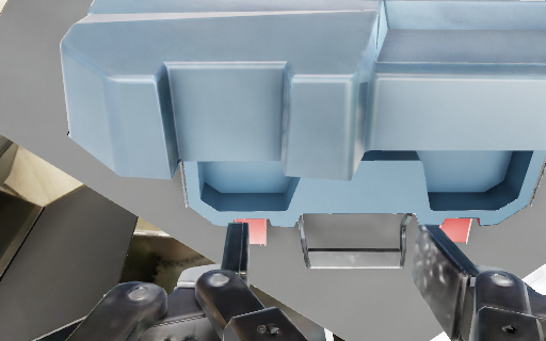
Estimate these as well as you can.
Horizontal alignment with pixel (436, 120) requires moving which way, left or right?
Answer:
Right
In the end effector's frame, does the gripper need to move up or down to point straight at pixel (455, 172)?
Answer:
Down
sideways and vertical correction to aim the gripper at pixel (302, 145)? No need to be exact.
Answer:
0.01 m to the left; 0.03 m up
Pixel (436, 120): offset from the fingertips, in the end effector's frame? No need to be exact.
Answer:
0.05 m to the right; 0.04 m up; 0.03 m forward
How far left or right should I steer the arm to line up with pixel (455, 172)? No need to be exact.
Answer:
0.21 m to the right
